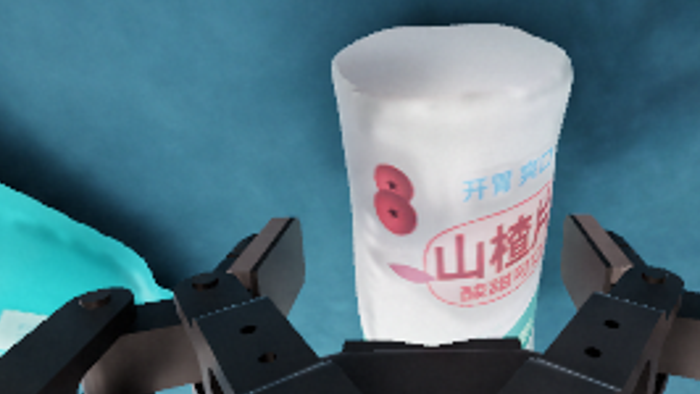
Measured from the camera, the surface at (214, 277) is 11 centimeters away.
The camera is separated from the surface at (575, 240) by 13 centimeters.
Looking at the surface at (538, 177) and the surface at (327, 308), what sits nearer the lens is the surface at (538, 177).
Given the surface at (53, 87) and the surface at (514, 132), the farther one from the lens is the surface at (53, 87).
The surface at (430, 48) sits 13 centimeters from the camera.
